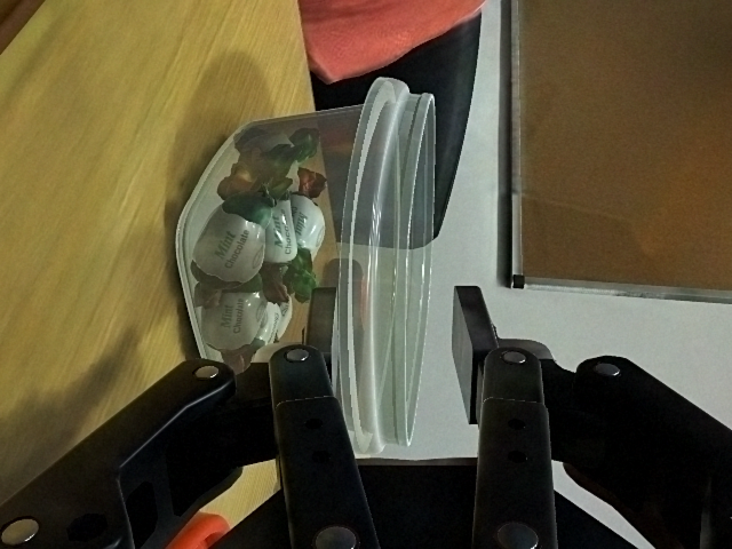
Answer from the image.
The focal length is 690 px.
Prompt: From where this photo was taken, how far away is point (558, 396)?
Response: Somewhere near 0.145 m.

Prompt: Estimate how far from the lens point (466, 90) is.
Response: About 0.669 m from the camera.

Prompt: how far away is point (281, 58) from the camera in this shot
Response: About 0.319 m.

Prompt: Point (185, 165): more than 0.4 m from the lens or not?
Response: No.

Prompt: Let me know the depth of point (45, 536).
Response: Approximately 0.102 m.

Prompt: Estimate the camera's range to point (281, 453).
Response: 0.116 m, roughly.

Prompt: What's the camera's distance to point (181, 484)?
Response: About 0.146 m from the camera.

